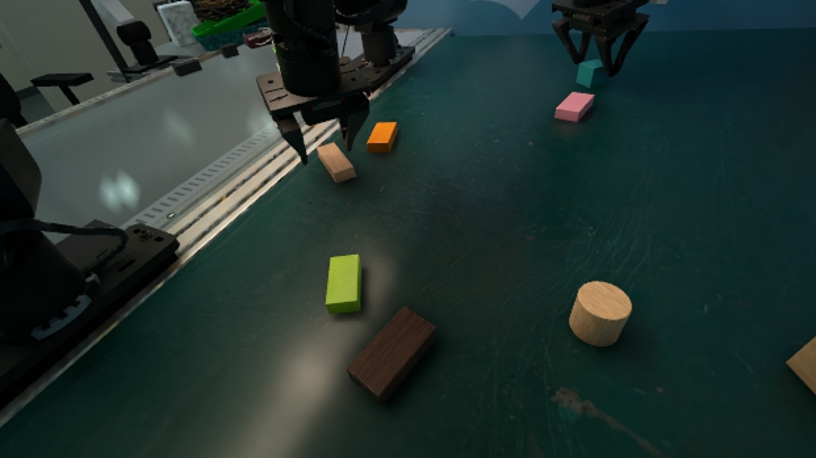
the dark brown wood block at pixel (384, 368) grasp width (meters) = 0.030
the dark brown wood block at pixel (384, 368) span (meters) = 0.059
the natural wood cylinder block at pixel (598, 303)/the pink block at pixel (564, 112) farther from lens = pink block
